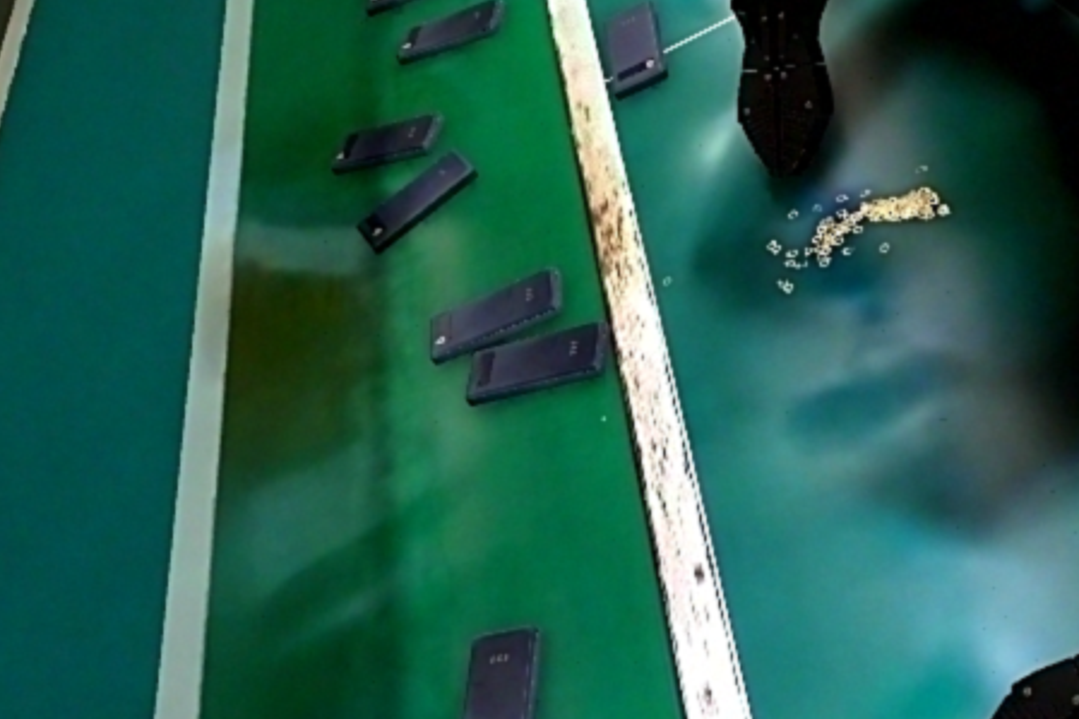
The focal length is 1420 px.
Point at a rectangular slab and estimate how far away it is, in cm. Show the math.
Pixel: (498, 321)
Opposite edges: (430, 343), (561, 288)
Size in the image = sqrt((561 - 430)**2 + (343 - 288)**2) = 142 px
True size ~ 11.4 cm
Depth = focal length * true size / size in the image = 1420 * 11.4 / 142 = 114.0 cm
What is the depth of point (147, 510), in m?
1.176
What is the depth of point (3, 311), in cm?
150.5
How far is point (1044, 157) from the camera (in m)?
0.940
